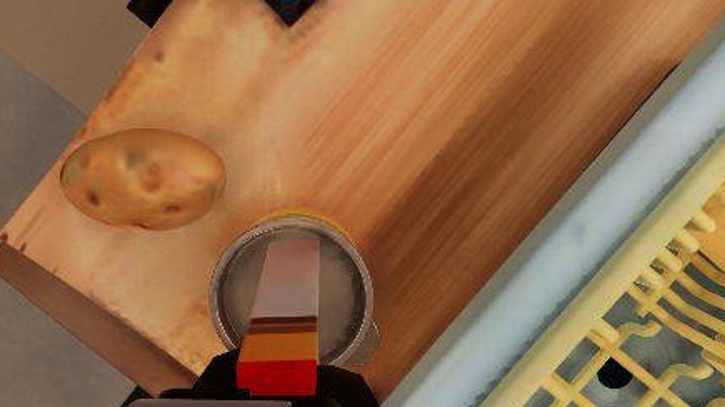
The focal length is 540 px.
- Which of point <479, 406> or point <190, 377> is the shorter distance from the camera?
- point <479, 406>
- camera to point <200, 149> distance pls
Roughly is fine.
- 0.22 meters
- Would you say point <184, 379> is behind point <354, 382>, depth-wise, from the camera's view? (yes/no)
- yes
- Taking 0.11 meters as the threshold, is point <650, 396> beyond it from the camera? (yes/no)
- yes
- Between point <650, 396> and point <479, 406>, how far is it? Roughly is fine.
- 0.10 meters
